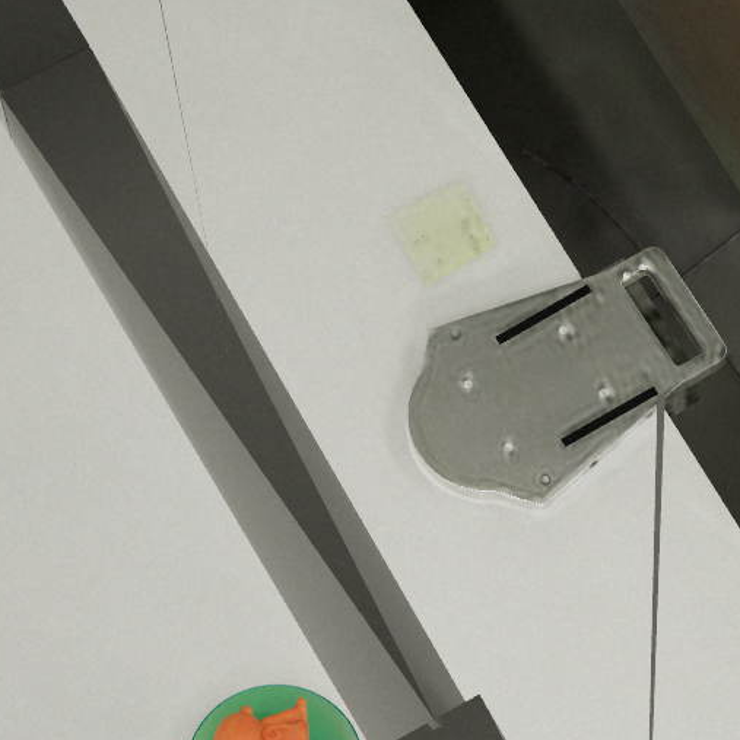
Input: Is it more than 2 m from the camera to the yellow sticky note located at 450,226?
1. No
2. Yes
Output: 2
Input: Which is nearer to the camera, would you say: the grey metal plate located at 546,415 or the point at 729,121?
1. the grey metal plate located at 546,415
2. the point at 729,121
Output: 1
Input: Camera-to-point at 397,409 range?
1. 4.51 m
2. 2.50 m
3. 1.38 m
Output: 1
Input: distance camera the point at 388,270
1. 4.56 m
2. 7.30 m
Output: 1
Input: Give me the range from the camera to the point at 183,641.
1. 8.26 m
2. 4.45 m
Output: 2
